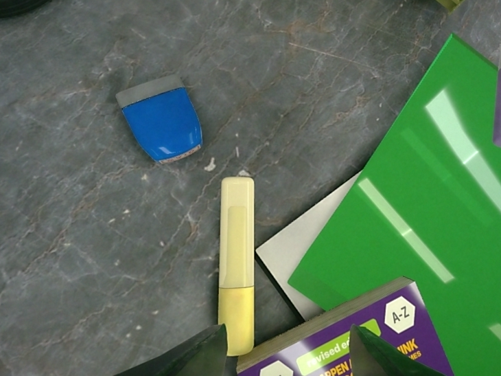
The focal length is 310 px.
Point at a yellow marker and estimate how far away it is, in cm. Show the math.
Pixel: (237, 273)
Opposite edges: (236, 176), (236, 287)
Size in pixels = 287 - 176 = 111 px
Real size ~ 7.5 cm
Distance = focal length * real size / size in pixels = 310 * 7.5 / 111 = 20.9 cm
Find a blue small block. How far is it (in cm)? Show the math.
Pixel: (162, 135)
Opposite edges: (152, 96), (179, 159)
Size in pixels = sqrt((179 - 152)**2 + (159 - 96)**2) = 69 px
Real size ~ 4.5 cm
Distance = focal length * real size / size in pixels = 310 * 4.5 / 69 = 20.2 cm
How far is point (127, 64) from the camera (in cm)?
23.3
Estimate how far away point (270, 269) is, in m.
0.227
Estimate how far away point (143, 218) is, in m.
0.219
